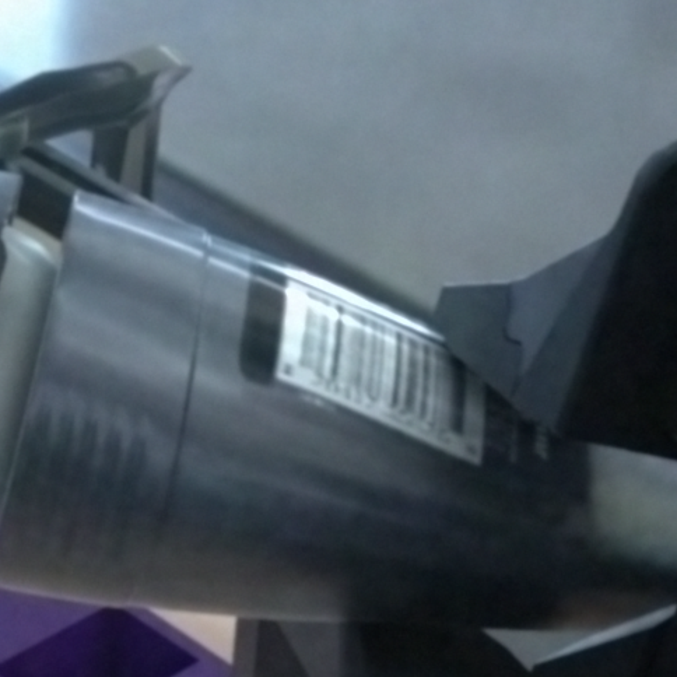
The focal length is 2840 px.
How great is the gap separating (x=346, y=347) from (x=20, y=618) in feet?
1.48

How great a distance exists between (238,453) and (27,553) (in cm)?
2.5

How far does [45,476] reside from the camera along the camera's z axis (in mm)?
292

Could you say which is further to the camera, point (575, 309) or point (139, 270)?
point (139, 270)

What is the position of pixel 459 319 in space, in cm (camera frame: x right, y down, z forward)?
(1.3, -0.2, 30.5)

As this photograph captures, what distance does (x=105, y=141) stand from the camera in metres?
1.02

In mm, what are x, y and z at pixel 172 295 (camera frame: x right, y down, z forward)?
(-17, -4, 297)

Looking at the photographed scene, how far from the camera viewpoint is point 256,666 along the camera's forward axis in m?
0.62

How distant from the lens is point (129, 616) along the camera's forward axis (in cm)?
74.7

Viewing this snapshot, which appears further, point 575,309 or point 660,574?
point 660,574

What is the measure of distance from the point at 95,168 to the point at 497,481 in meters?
0.75

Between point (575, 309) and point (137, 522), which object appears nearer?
point (575, 309)

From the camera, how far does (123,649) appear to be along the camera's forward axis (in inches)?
29.57

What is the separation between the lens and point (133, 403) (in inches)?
11.48

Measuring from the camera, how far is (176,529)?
0.967 feet

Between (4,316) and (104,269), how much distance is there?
12 millimetres

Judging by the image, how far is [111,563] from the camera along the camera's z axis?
11.72 inches

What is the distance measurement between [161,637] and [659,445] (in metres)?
0.50

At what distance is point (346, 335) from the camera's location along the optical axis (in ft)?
1.00

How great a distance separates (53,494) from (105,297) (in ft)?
0.07

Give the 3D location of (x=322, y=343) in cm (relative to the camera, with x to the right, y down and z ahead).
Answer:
(-0.2, 0.1, 30.1)
